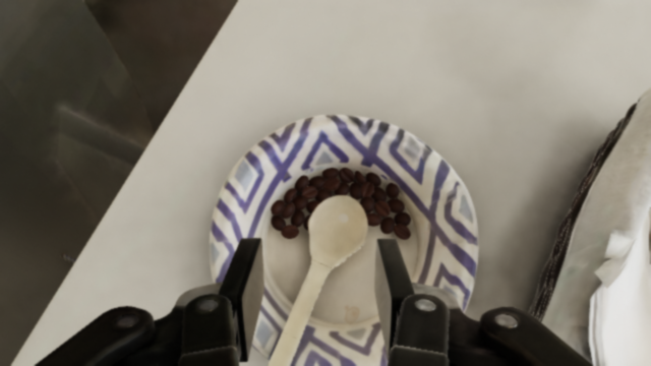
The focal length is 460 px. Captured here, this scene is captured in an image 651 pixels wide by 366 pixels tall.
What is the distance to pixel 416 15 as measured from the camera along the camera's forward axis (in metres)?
0.340

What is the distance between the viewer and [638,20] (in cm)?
34.1

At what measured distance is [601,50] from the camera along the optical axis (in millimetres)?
334

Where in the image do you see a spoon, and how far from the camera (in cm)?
(333, 241), 28.8 cm

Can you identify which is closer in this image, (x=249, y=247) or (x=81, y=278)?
(x=249, y=247)

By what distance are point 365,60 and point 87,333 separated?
0.881 feet

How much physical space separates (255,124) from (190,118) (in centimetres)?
4.5

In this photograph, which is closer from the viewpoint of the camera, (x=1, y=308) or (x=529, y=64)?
(x=529, y=64)

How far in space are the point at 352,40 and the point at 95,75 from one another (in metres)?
1.005

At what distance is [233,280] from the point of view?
0.431 ft

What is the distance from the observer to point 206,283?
287 mm

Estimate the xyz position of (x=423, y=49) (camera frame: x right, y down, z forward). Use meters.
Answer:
(0.071, -0.097, 0.333)

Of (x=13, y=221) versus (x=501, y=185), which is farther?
(x=13, y=221)

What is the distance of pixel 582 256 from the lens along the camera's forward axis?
219mm

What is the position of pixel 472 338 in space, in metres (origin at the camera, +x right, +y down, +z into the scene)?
(0.036, 0.038, 0.113)

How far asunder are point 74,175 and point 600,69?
1069 millimetres

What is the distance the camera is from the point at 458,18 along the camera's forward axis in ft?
1.114

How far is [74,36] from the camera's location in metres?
1.164
